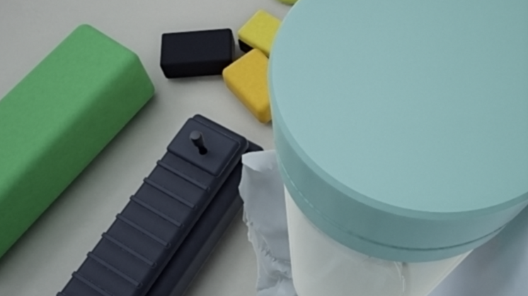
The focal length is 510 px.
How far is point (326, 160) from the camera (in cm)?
11.5
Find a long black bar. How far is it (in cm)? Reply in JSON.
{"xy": [144, 270], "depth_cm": 29.7}
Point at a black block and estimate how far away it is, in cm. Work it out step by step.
Location: (187, 51)
Endpoints: (160, 56), (234, 50)
Span in pixels = √((234 - 160)² + (56 - 50)²) = 74 px
Actual span ≈ 5.5 cm
Depth = focal length · actual span / span in pixels = 510 · 5.5 / 74 = 37.9 cm
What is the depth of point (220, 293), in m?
0.331
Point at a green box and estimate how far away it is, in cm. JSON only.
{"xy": [47, 149], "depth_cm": 32.7}
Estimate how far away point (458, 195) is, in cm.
11.1
